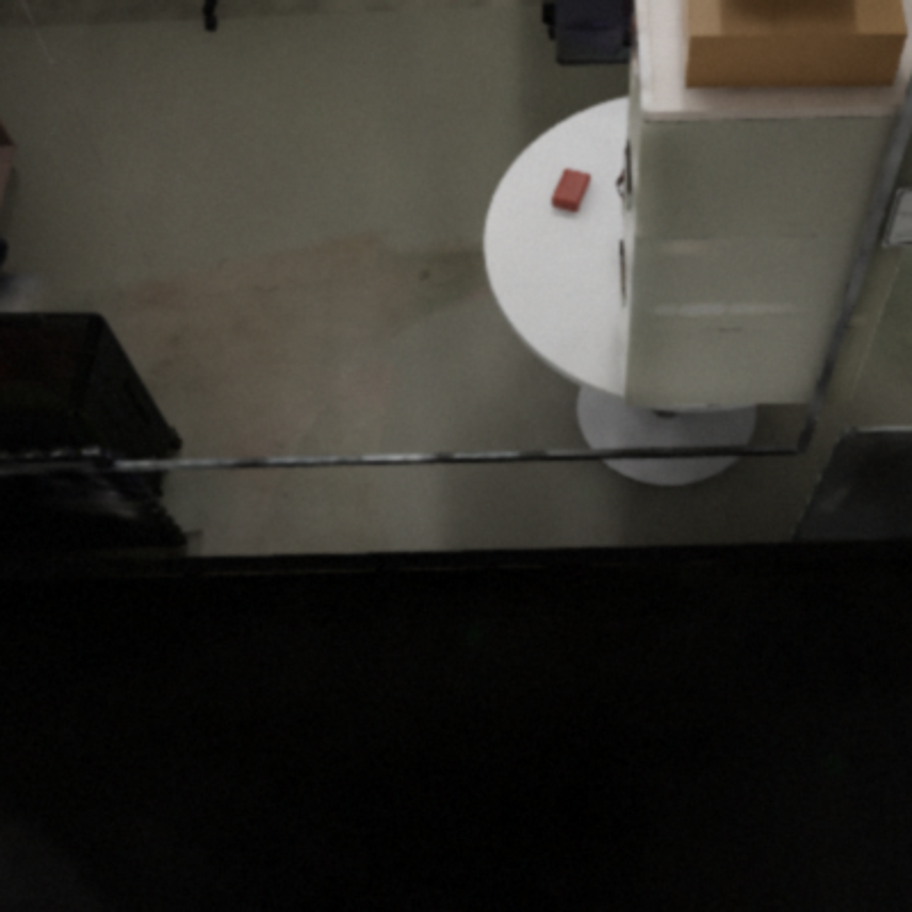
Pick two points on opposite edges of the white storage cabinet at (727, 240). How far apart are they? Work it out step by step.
Real span: about 41.7 cm
Endpoints: (622, 208), (847, 277)
Span in pixels = sqrt((847 - 622)^2 + (277 - 208)^2) = 235 px
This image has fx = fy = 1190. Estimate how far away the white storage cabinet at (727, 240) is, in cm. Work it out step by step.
Depth = focal length * real span / span in pixels = 1190 * 41.7 / 235 = 211.2 cm
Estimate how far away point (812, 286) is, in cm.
212.7
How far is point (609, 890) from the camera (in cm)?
271.9
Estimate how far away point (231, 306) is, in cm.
359.2
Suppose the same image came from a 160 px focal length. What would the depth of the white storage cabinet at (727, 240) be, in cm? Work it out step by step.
Depth = focal length * real span / span in pixels = 160 * 41.7 / 235 = 28.4 cm
